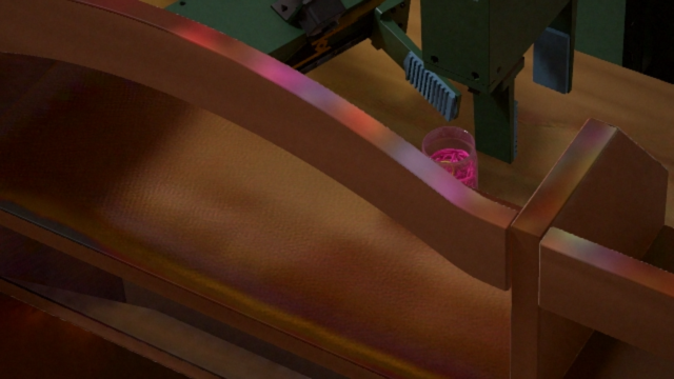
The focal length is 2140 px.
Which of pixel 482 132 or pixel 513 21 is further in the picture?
pixel 482 132

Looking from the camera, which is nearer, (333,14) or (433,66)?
(433,66)

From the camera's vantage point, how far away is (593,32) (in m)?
2.27

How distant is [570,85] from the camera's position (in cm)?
128.0

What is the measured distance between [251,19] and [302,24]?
1.42 inches

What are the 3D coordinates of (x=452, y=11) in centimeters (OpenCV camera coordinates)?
(6.1, -9.4, 112.4)

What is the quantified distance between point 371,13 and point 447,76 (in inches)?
10.30

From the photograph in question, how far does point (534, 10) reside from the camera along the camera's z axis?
1161 millimetres

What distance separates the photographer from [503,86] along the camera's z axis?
1171 mm

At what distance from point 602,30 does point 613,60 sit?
0.160 feet

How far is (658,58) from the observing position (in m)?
2.15

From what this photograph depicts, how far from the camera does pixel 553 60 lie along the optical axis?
126.7 cm

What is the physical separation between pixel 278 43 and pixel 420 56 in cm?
9.3

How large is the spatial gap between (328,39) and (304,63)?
0.02 m

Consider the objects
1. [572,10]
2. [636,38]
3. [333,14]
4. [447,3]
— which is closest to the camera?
[447,3]

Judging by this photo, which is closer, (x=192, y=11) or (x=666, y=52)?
(x=192, y=11)

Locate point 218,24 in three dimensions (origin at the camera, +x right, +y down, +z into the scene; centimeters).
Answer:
(-7.6, -10.6, 137.6)

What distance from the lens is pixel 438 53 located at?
3.780ft

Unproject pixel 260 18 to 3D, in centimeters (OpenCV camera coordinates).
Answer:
(-4.9, -11.1, 138.1)

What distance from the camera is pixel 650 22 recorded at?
6.919 ft

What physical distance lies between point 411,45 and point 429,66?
0.22m

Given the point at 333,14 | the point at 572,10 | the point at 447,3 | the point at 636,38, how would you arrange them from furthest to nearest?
the point at 636,38 > the point at 333,14 > the point at 572,10 > the point at 447,3

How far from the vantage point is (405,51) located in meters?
1.39
